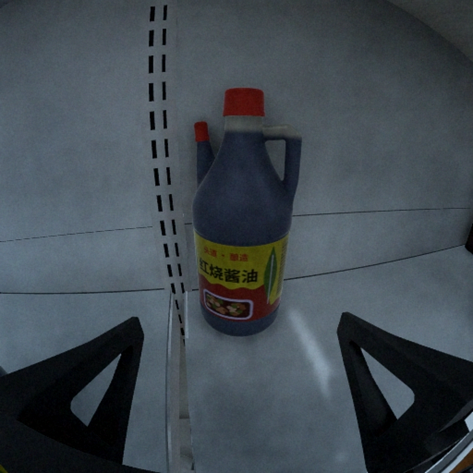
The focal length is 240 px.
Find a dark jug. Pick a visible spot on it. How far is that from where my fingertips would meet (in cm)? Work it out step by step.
Where the fingertips would meet: at (240, 329), depth ≈ 10.7 cm
Dark jug: at (227, 249), depth ≈ 17.6 cm
Forward = object depth - fingertip depth = 17.6 - 10.7 = 6.9 cm
Right of the fingertips ≈ -0.9 cm
Down from the fingertips ≈ -3.4 cm
Straight-line distance = sqrt(forward^2 + right^2 + down^2) = sqrt(6.9^2 + (-0.9)^2 + (-3.4)^2) = 7.7 cm
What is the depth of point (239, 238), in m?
0.170
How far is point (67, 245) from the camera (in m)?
0.233
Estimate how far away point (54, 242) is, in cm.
22.8
